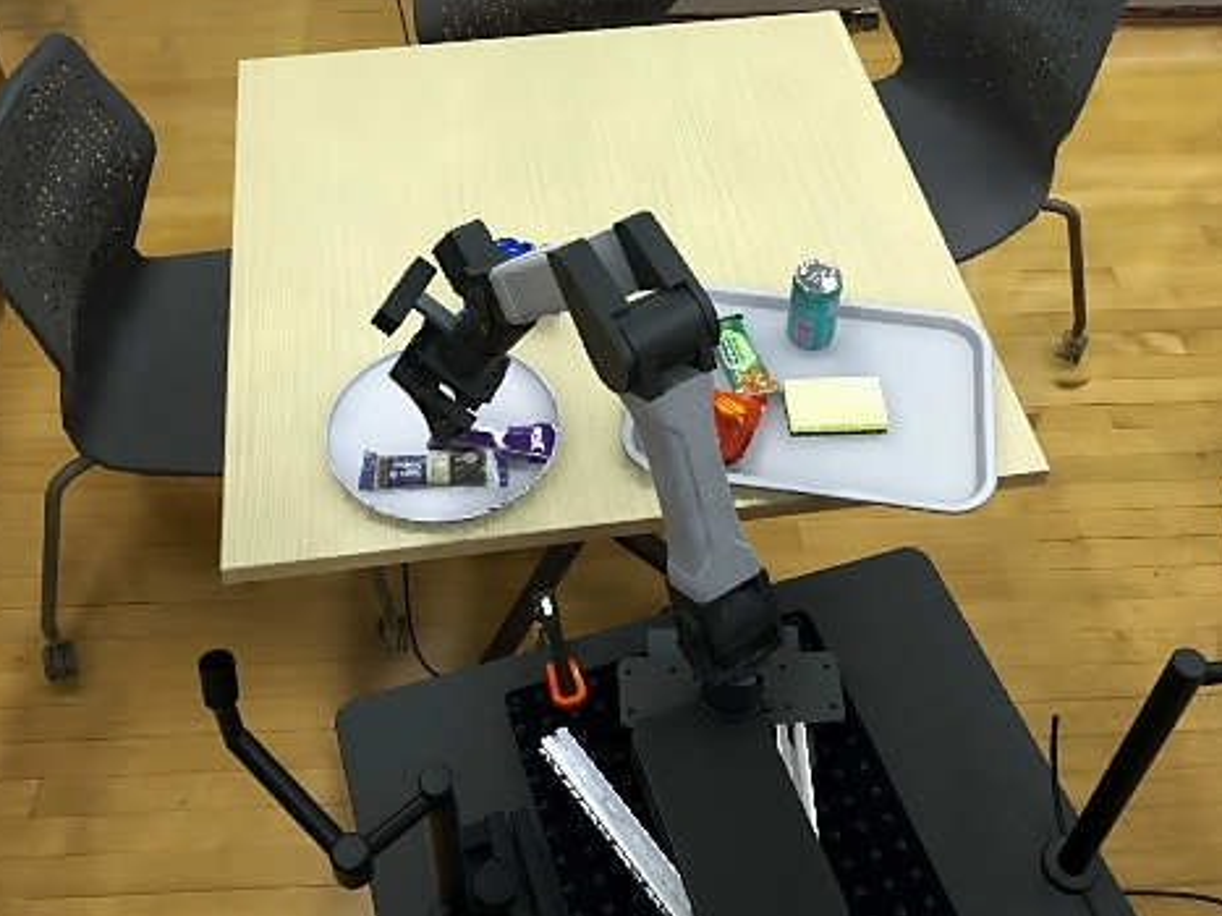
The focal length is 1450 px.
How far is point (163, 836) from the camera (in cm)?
205.5
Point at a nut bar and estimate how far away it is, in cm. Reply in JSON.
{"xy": [380, 477], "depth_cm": 159.1}
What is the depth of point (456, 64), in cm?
214.9
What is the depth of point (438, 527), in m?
1.565
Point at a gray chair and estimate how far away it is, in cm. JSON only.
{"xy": [990, 166], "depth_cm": 245.4}
